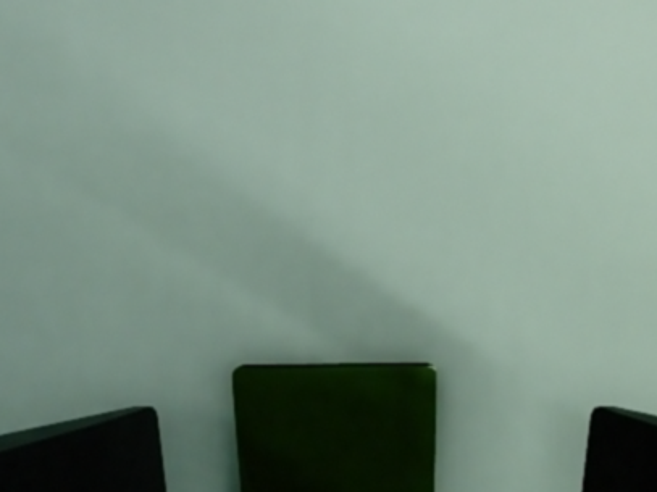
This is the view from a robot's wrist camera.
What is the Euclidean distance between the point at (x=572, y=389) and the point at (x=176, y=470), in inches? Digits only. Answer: 2.6
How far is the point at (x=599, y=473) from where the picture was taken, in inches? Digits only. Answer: 2.7
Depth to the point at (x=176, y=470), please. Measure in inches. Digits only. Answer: 4.0
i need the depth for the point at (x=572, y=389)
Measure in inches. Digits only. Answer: 3.7
